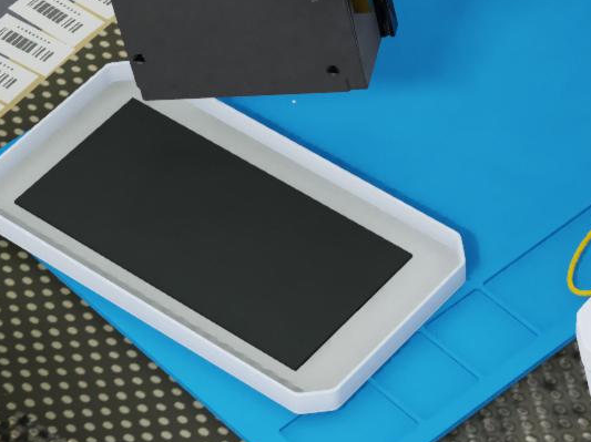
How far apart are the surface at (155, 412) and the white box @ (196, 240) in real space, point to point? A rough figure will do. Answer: 7 centimeters
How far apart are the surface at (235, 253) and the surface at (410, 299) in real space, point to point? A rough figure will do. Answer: 7 centimeters
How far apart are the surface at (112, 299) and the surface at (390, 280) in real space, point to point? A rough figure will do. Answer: 10 centimeters
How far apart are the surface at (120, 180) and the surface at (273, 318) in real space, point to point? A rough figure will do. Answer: 9 centimeters
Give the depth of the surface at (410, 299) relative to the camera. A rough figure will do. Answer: 106 centimeters
